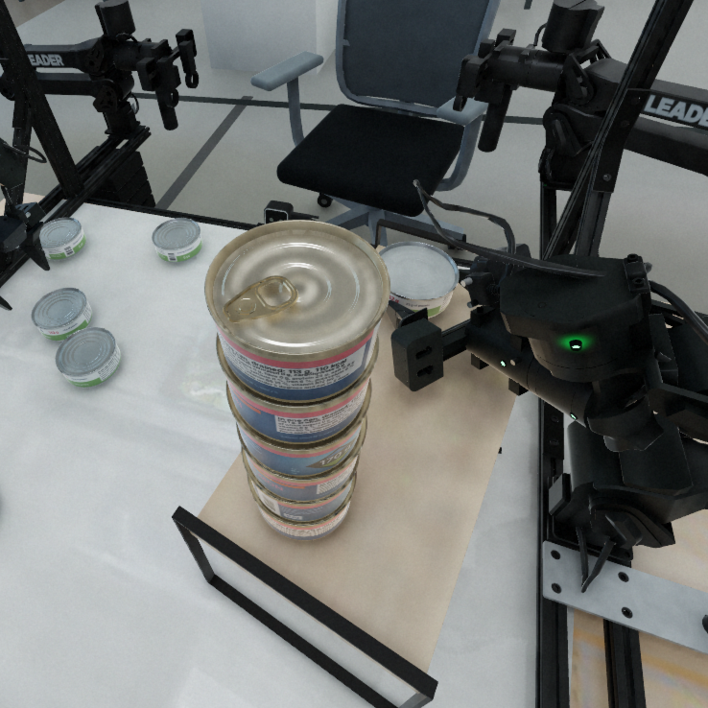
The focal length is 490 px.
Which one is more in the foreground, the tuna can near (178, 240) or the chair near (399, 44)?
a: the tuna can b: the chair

a

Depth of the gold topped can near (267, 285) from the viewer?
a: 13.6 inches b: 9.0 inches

b

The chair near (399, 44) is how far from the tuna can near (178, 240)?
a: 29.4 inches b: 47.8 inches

b

